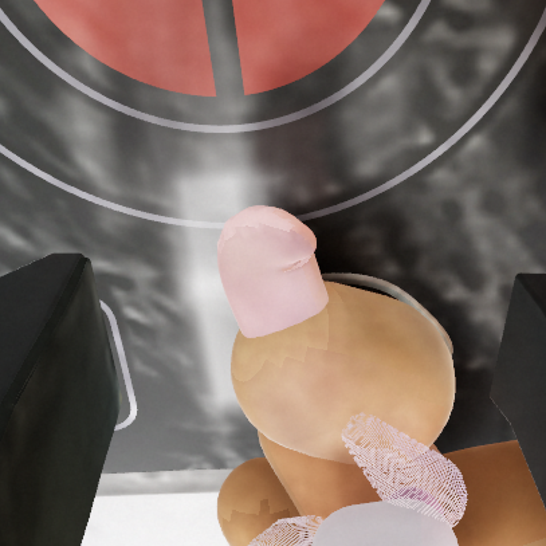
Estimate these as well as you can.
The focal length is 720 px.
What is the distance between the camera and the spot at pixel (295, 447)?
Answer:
Approx. 9.5 cm
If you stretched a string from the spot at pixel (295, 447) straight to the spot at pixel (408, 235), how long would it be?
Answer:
Approx. 3.5 cm
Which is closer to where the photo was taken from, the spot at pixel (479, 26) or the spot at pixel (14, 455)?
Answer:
The spot at pixel (14, 455)
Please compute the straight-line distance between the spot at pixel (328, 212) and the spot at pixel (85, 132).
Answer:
Approx. 3.6 cm
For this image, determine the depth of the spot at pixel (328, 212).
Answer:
Approx. 10.4 cm
